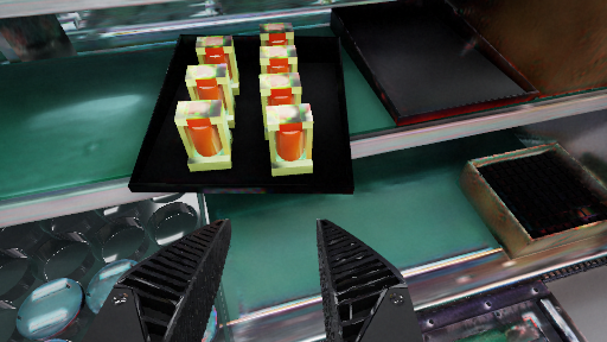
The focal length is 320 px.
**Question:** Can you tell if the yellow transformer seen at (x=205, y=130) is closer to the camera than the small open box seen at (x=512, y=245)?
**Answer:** yes

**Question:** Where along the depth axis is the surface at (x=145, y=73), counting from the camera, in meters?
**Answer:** Estimated at 0.352 meters.

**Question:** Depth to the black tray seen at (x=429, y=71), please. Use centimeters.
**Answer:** About 35.3 centimeters.

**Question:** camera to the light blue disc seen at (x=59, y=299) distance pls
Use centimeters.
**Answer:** About 33.8 centimeters.

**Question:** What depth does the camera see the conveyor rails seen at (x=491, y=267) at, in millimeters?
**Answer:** 400 millimeters or so.

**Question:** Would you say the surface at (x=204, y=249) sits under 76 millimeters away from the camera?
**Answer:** no

